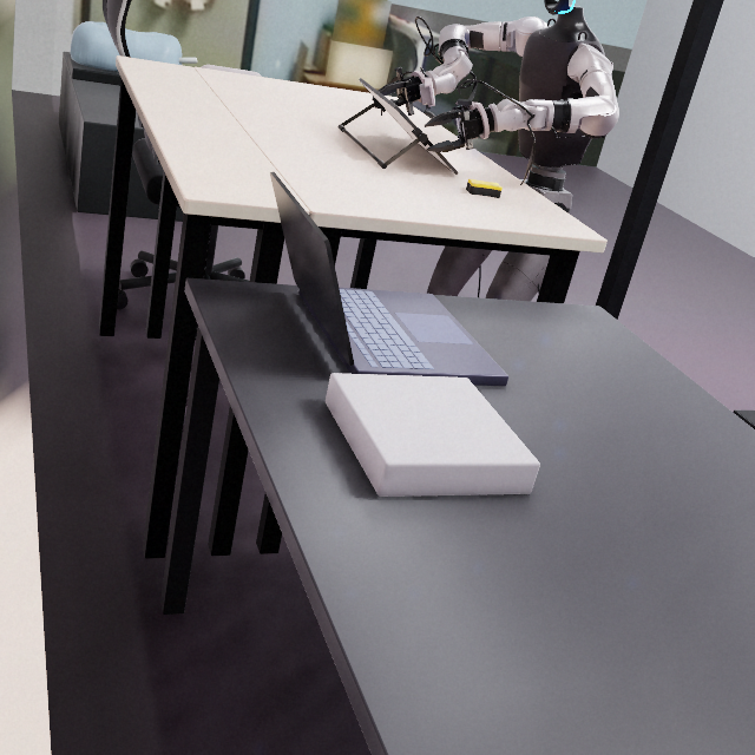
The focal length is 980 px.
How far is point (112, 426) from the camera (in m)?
2.364
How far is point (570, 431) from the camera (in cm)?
135.3
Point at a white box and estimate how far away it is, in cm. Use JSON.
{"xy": [445, 444], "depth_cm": 114.8}
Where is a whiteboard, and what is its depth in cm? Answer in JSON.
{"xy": [418, 139], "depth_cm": 196.3}
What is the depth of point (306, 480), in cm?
110.0
